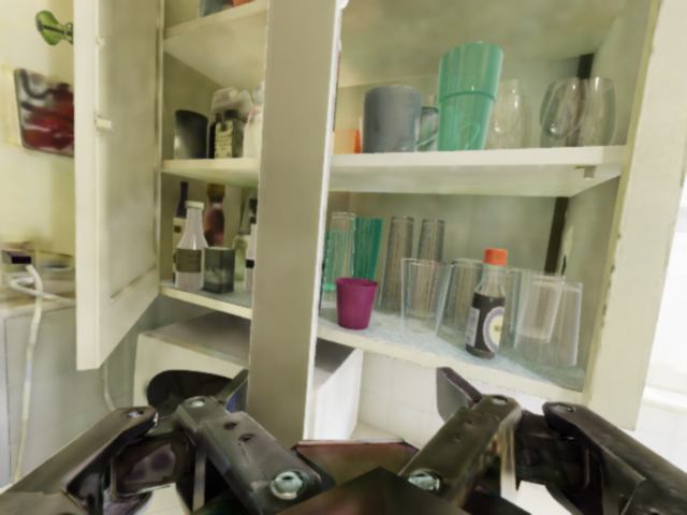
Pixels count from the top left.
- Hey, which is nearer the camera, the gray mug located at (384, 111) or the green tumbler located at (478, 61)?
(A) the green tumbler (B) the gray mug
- A
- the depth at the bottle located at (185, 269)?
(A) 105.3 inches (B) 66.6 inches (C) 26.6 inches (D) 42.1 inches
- C
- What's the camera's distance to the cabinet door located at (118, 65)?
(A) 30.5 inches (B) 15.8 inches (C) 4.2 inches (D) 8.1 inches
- B
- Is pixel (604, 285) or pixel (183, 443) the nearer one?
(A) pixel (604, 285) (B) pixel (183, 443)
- B
